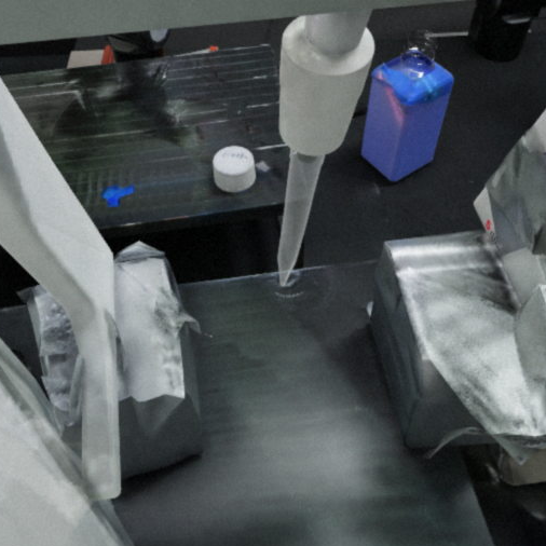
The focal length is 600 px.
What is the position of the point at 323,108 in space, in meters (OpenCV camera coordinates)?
(0.021, -0.068, 0.243)

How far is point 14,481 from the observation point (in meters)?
0.15

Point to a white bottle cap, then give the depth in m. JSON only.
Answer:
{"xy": [235, 161], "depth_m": 0.557}

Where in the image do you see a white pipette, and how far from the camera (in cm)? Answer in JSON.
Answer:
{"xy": [312, 60], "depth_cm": 22.7}

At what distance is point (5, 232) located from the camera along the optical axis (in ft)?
0.74

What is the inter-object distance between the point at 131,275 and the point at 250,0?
0.25 metres

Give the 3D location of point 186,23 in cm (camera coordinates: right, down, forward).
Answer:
(-2.5, -7.1, 16.5)

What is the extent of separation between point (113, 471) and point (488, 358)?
0.21 m

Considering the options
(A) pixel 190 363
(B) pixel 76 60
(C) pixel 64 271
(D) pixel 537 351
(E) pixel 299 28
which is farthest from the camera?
(B) pixel 76 60

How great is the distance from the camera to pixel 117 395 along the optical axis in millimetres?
330

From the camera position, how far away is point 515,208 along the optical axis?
1.154 ft

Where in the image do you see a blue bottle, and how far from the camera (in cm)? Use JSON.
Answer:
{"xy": [418, 113], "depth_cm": 68.6}

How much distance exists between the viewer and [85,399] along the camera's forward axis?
1.035 feet

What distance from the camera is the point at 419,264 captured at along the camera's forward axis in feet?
1.24

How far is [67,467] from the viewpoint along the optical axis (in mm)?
289

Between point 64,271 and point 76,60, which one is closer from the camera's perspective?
point 64,271

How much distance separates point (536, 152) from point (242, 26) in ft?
2.56

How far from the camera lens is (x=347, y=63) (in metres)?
0.23

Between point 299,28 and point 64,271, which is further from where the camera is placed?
point 64,271

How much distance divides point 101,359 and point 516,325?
234 millimetres
